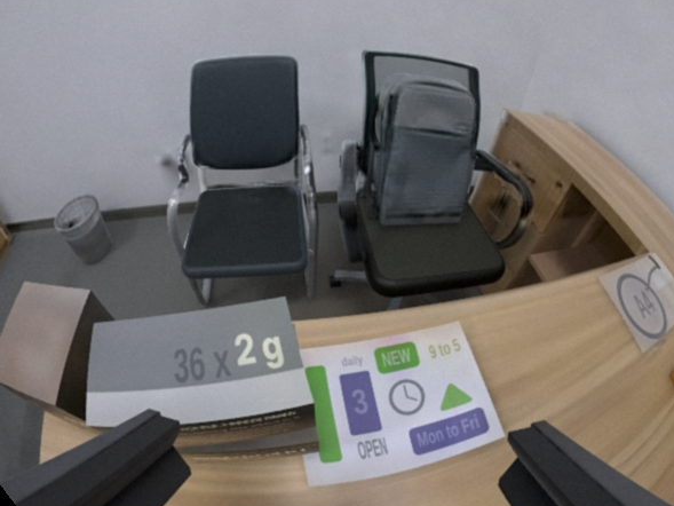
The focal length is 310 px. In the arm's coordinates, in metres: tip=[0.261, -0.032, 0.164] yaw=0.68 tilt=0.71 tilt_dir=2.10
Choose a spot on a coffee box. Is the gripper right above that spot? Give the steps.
Coffee box: pixel (217, 394)
Spot straight below the gripper: (328, 466)
Error right in the picture ≈ -0.061 m
Error up in the picture ≈ 0.023 m
Picture right, in the arm's axes = (cos(yaw), sin(yaw)) = (cos(0.68), sin(0.68)) = (0.778, 0.629)
Picture up, in the arm's axes = (-sin(yaw), cos(yaw)) = (-0.629, 0.778)
Move = error right × picture right + error up × picture up = -0.061 × (0.778, 0.629) + 0.023 × (-0.629, 0.778) = (-0.062, -0.020) m
Goal = tip + move = (0.261, -0.032) + (-0.062, -0.020) = (0.199, -0.052) m
Distance to move = √((-0.062)² + (-0.020)²) = 0.065 m
Lined up (within 0.02 m)? 0.065 ≥ 0.02, so no
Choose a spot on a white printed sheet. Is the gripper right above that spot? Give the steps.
White printed sheet: pixel (394, 389)
Spot straight below the gripper: (328, 466)
Error right in the picture ≈ 0.067 m
Error up in the picture ≈ 0.087 m
Picture right, in the arm's axes = (cos(yaw), sin(yaw)) = (cos(0.68), sin(0.68)) = (0.778, 0.629)
Picture up, in the arm's axes = (-sin(yaw), cos(yaw)) = (-0.629, 0.778)
Move = error right × picture right + error up × picture up = 0.067 × (0.778, 0.629) + 0.087 × (-0.629, 0.778) = (-0.003, 0.110) m
Goal = tip + move = (0.261, -0.032) + (-0.003, 0.110) = (0.258, 0.078) m
Distance to move = √((-0.003)² + 0.110²) = 0.110 m
Lined up (within 0.02 m)? 0.110 ≥ 0.02, so no
